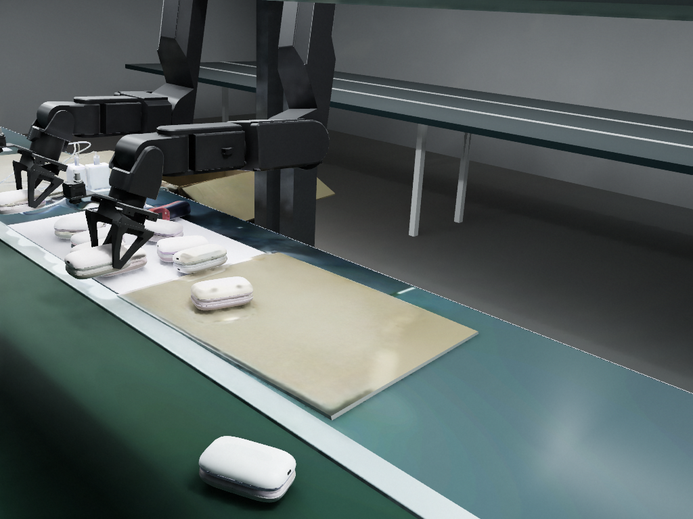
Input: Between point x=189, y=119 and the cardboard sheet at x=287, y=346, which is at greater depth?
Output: point x=189, y=119
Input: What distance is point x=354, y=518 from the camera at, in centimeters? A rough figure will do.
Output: 68 cm
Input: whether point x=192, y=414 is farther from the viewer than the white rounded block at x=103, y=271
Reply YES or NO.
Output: NO
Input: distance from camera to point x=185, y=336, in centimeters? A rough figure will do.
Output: 101 cm
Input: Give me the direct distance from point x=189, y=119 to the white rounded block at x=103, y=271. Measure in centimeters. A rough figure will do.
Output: 65 cm
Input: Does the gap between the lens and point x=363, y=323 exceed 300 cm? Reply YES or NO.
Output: NO
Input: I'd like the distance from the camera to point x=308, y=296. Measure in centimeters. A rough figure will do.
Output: 116 cm
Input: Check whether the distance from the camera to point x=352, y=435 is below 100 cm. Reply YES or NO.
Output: YES
